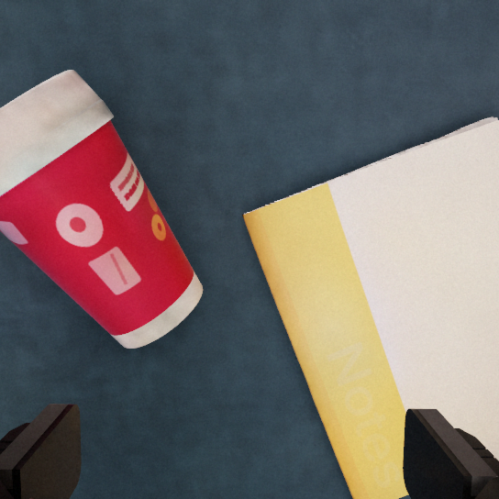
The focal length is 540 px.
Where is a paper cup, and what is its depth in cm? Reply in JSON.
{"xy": [113, 234], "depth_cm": 23.7}
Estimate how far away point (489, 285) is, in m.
0.311
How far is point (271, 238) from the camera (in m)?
0.300
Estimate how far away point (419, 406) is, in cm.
33.0
